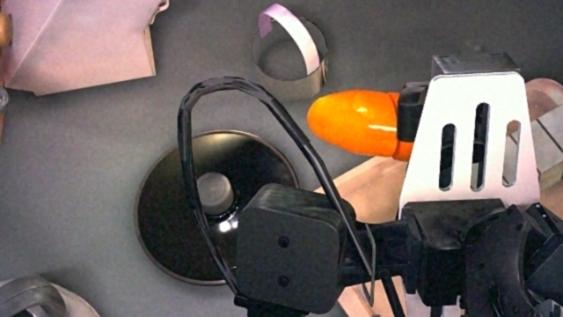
Before I pick it up, is the biscuit cutter at pixel (292, 25) wider than 8 cm?
[A] No
[B] Yes
Answer:
[A]
